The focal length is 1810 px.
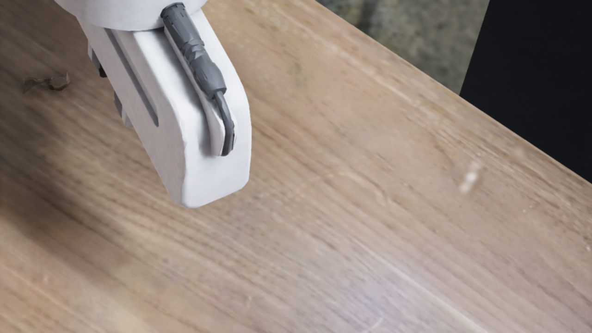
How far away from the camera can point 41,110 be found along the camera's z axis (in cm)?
98.9

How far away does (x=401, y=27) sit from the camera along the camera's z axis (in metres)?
2.043

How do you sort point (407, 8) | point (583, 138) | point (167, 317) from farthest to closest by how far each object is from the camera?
point (407, 8) > point (583, 138) > point (167, 317)

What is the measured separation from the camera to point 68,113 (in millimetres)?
990

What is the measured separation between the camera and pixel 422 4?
2058 millimetres

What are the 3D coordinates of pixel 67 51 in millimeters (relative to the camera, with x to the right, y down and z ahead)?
(-127, -64, 1007)

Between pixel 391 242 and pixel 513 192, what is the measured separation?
0.245ft

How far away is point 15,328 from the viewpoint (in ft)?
3.061

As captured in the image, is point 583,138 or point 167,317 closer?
point 167,317

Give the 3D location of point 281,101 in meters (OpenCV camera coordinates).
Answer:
(-0.008, -0.036, 1.003)

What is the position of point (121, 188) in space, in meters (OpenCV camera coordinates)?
(-0.094, 0.012, 0.972)

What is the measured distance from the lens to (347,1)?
205.2cm

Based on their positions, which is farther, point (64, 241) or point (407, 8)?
point (407, 8)

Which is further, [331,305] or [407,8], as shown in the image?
[407,8]

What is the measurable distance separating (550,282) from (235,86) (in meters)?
0.261

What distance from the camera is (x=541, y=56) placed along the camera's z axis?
53.64 inches

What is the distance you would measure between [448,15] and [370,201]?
43.25 inches

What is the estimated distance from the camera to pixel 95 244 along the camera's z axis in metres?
0.957

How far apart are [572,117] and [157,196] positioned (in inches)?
20.43

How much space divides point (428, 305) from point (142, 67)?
0.243 m

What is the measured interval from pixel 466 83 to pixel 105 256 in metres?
0.570

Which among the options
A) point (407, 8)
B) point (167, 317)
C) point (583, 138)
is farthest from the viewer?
point (407, 8)

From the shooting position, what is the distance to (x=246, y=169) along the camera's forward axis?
821mm
